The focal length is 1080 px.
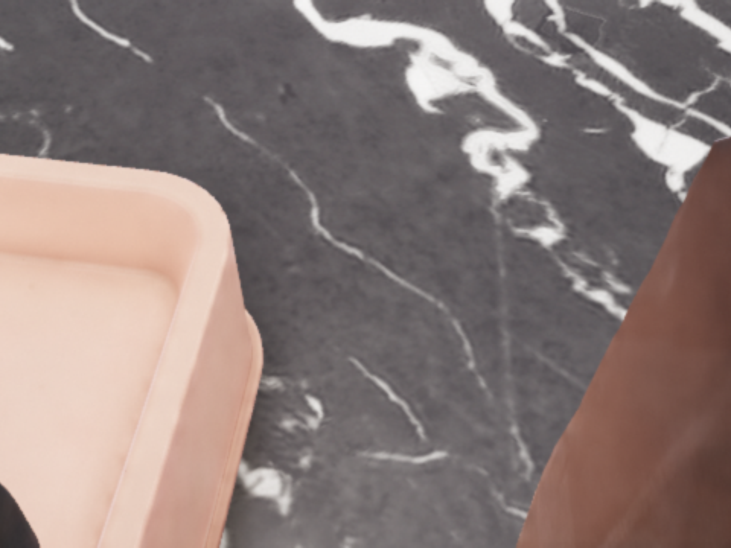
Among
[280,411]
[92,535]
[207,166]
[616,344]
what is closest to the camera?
[616,344]

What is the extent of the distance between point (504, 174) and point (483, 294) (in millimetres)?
39

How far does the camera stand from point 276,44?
0.964ft

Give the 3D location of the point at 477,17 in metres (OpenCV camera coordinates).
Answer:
(0.031, -0.072, 0.304)

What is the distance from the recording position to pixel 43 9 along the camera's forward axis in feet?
0.994

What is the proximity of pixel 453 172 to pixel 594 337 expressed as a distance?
5.7 centimetres

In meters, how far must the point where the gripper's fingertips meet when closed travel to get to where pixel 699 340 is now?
0.054

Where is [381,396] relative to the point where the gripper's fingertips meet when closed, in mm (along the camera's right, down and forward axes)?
(11, 3, 117)

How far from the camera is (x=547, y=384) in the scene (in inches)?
8.63

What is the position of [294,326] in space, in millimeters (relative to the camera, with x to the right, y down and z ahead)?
(-15, 11, 228)

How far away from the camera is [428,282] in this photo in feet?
0.778

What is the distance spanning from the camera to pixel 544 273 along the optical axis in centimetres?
24.0

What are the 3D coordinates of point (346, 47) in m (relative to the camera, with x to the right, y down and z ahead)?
(-0.005, -0.062, 0.293)

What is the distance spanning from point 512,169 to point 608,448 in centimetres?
19.5

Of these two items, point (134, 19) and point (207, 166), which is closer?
point (207, 166)

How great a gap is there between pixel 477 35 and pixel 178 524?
175mm

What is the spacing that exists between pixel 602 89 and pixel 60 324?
0.510 ft

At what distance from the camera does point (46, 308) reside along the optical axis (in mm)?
206

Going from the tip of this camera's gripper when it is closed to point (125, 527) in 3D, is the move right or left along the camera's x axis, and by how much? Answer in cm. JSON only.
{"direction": "left", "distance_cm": 2.7}

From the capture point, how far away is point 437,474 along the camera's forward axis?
0.205m

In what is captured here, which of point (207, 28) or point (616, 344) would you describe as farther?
point (207, 28)

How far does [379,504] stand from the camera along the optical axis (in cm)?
20.0

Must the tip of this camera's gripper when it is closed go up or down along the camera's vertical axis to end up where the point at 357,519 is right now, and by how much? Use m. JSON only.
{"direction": "down", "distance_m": 0.024}

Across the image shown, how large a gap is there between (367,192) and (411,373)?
54mm

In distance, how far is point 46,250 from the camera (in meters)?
0.212

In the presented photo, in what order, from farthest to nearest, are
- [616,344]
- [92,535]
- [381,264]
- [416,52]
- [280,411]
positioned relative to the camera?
[416,52] > [381,264] > [280,411] > [92,535] > [616,344]

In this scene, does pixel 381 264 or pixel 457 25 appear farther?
pixel 457 25
